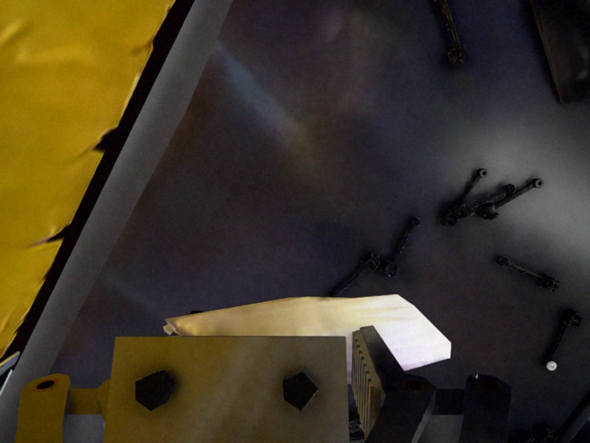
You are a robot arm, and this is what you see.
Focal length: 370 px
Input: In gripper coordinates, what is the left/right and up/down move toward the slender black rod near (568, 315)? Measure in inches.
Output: Right by 8.6 in, then down by 1.6 in.
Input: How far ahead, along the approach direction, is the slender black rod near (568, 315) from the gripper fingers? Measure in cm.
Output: 11.5 cm.
